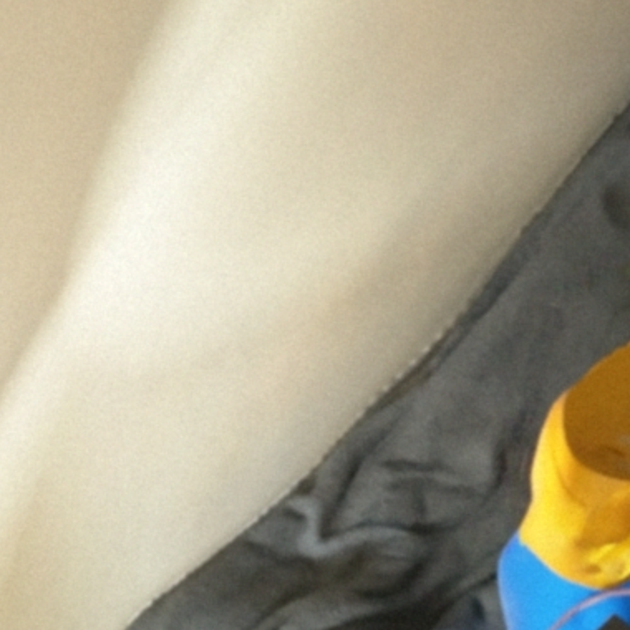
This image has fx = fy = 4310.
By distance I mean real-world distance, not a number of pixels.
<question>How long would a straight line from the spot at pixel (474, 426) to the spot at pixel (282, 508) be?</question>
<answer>Best guess: 0.25 metres.</answer>
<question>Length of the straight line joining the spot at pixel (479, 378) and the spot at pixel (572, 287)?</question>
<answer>It's about 0.17 metres.</answer>
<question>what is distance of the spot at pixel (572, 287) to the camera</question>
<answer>4.98 metres from the camera.</answer>
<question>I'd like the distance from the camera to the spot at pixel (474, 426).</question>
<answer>It's 4.87 metres away.</answer>
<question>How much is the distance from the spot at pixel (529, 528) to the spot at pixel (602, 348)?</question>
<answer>My estimate is 0.46 metres.</answer>
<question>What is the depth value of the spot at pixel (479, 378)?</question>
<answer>4.90 metres, roughly.</answer>
